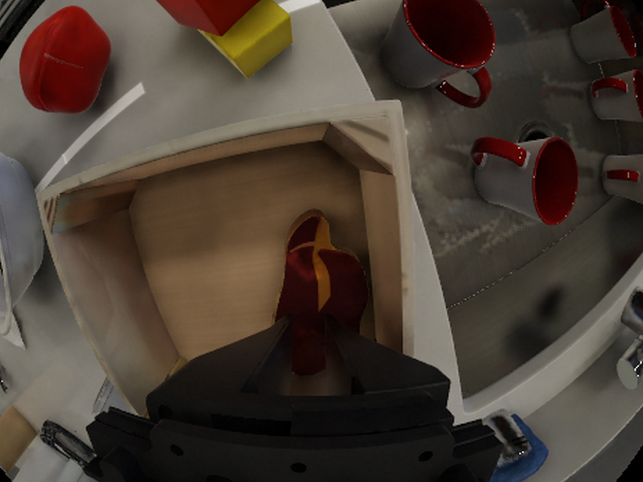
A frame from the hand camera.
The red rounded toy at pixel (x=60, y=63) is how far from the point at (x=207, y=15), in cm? 8
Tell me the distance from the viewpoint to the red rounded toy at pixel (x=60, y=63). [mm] 60
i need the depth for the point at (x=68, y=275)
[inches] 3
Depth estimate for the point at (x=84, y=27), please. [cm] 6
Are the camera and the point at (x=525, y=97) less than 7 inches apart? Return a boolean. False
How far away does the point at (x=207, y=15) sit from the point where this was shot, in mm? 62
